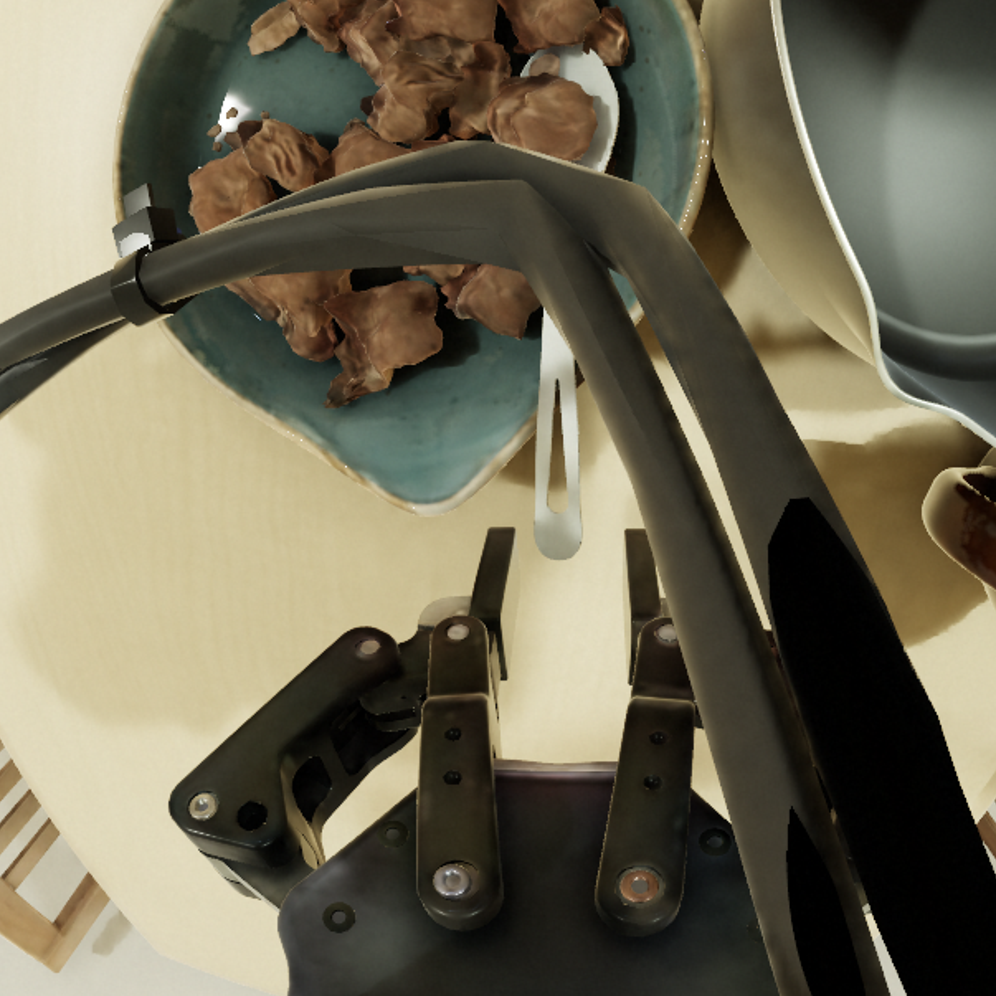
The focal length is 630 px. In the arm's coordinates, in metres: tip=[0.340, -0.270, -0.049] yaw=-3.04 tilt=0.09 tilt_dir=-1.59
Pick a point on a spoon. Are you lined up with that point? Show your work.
Spoon: pixel (565, 532)
Where the gripper would land: (570, 544)
Offset right in the image: about -0.002 m
Offset up in the image: about 0.003 m
Image right, in the arm's axes = (cos(yaw), sin(yaw)) = (cos(-3.04), sin(-3.04)) = (-0.995, -0.101)
Image up, in the arm's axes = (-sin(yaw), cos(yaw)) = (0.101, -0.995)
Move = offset right * image right + offset up * image up = -0.002 * (-0.995, -0.101) + 0.003 * (0.101, -0.995) = (0.002, -0.003) m
Target = tip + move = (0.340, -0.270) + (0.002, -0.003) = (0.342, -0.273) m
Distance to move = sqrt(0.002^2 + (-0.003)^2) = 0.004 m
Lined up (within 0.02 m)? 0.004 < 0.02, so yes
